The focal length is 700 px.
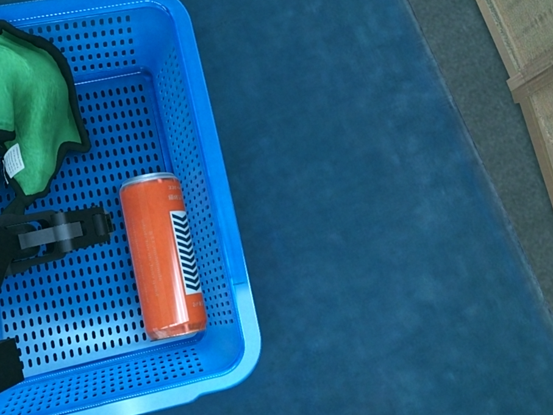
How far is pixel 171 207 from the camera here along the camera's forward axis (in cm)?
62.9

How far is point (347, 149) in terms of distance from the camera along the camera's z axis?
72.6cm

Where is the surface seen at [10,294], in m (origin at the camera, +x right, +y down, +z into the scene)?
(-0.248, 0.081, 0.646)

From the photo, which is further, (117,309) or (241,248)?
(117,309)

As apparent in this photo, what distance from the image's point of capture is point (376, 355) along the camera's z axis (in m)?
0.696

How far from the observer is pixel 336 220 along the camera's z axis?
71.2 centimetres

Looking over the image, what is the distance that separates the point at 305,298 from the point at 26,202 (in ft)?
0.914

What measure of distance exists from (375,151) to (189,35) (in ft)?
0.772

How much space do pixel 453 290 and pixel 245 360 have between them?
258 mm

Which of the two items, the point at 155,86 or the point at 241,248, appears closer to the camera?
the point at 241,248

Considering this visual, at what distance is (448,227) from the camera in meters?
0.730

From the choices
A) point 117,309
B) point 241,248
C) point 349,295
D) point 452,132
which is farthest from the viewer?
point 452,132

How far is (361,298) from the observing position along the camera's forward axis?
70.3cm

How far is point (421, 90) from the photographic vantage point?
75.0 cm

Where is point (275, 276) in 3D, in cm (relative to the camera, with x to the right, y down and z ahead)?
(-0.1, 6.9, 69.3)

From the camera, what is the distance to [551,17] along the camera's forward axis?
1436mm

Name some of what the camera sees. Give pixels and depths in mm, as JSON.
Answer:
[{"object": "blue basket", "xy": [153, 10], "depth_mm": 616}, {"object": "orange drink can", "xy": [142, 213], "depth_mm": 622}]

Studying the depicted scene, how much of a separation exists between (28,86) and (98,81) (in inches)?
4.33
